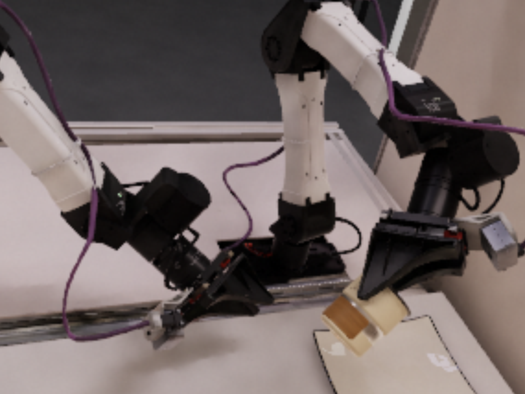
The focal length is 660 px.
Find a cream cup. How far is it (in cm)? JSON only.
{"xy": [369, 324], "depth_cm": 74.2}
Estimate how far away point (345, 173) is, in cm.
139.1
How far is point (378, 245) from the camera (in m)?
0.760
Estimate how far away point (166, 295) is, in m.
1.019
